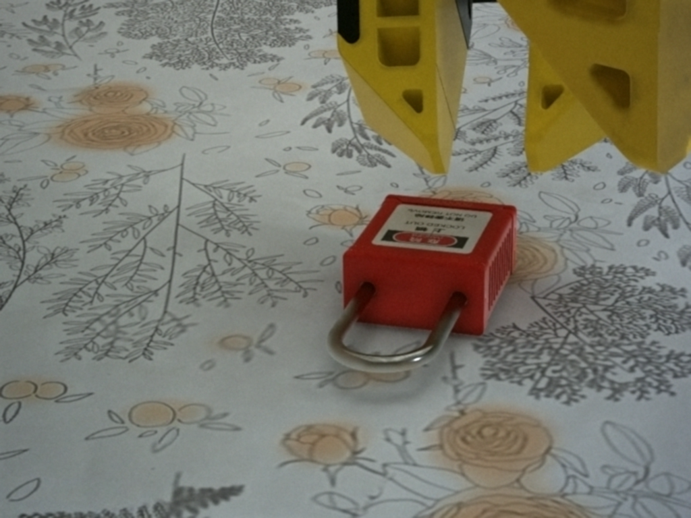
At what distance from the camera does pixel column 88, row 35 appear in metres? Leave out the unit.
0.704
At what distance from the camera does the red padlock at column 428, row 276 appear in metres? Leave out the unit.
0.424
At what distance from the camera does pixel column 687, row 286 appear in metres? Leave out the unit.
0.455
At what distance from the camera does pixel column 507, row 92 appear in metres? Leave out the unit.
0.621
At what distance from the camera does pixel column 638, row 195 appear in metres? Leave out the unit.
0.519
At what distance from the camera does pixel column 629, row 81 appear in metres? Leave out the unit.
0.201
Is the separation between pixel column 436, row 67 and the camera under 0.7m?
yes
Straight-line distance, the red padlock at column 428, row 276 to pixel column 507, row 92 in metres? Leave out the unit.
0.212
